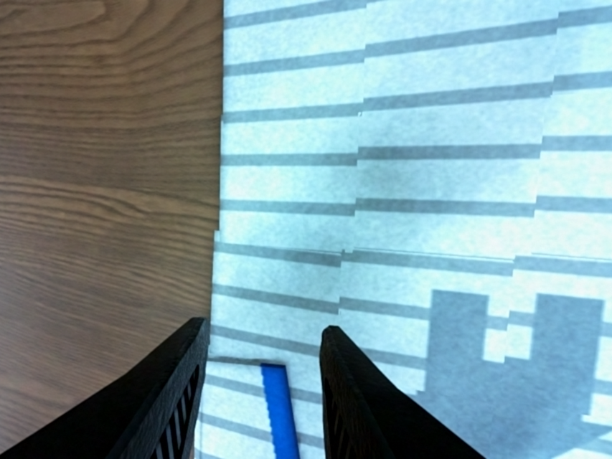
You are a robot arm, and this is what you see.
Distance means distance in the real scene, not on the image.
The spot at <255, 194> and the spot at <179, 257> are 69 mm apart.
Between the spot at <334, 438> and the spot at <179, 257>, the more distant from the lens is the spot at <179, 257>.
The estimated depth of the spot at <255, 194> from the camera is 185 mm.
The spot at <135, 124> has a depth from the camera of 208 mm.
As far as I can tell, the spot at <232, 118> is 185 mm from the camera.
The segment joining the spot at <325, 36> and the spot at <135, 124> has a length of 131 mm.
The direct distance between the spot at <334, 438> and the spot at <232, 118> works out to 163 mm.
